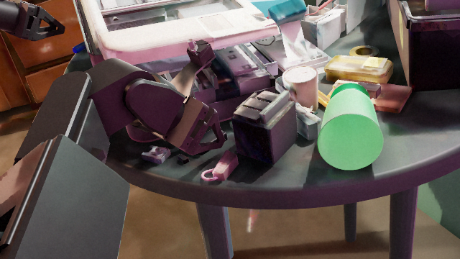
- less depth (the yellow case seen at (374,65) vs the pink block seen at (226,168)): the pink block
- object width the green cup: 79 millimeters
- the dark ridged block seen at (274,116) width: 94 millimeters
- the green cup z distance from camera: 697 millimeters
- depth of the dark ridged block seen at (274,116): 634 millimeters
